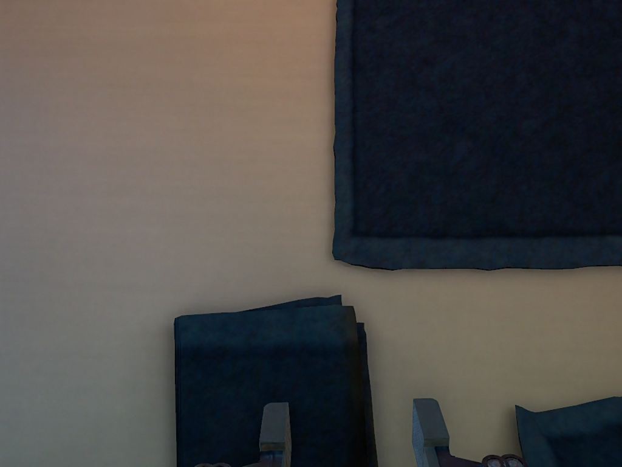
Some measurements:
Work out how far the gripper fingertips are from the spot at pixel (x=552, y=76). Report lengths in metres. 0.198 m, roughly.
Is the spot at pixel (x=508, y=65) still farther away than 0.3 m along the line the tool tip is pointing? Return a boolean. False
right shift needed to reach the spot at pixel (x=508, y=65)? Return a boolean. True
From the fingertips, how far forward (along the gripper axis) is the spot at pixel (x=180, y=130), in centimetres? That'd be 12.4 cm.
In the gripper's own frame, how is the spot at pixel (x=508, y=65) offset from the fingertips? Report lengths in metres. You'd move 0.085 m to the right, 0.106 m up and 0.139 m forward.
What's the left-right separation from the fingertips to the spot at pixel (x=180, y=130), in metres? 0.079 m to the left.
